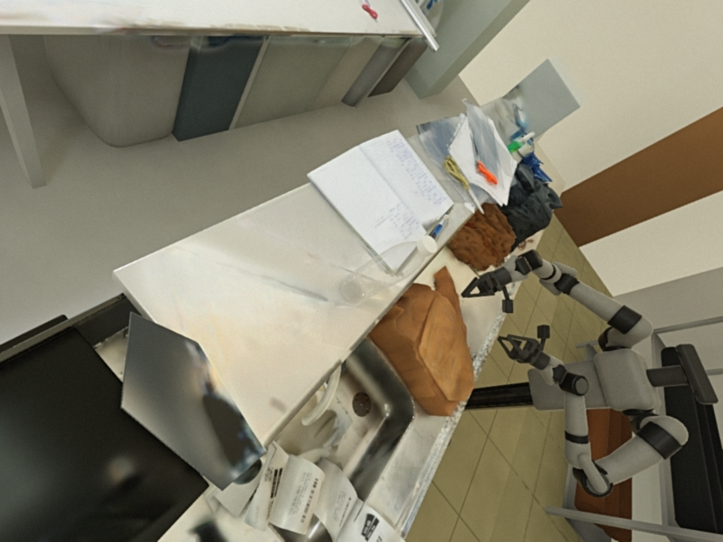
The open white notebook at column 392, row 179 sits 0.865m from the camera.
Relative to the camera, the clear plastic bottle at column 377, row 278 sits at a depth of 0.558m.
The Euclidean distance from the clear plastic bottle at column 377, row 278 to the white pattern sheet at column 462, row 139 measures 0.899m.
Comparing point column 654, row 455 with point column 496, row 331, the object at greater depth is point column 496, row 331.
Of the pair point column 391, row 189 and the white pattern sheet at column 462, row 139, the one farther out is the white pattern sheet at column 462, row 139.
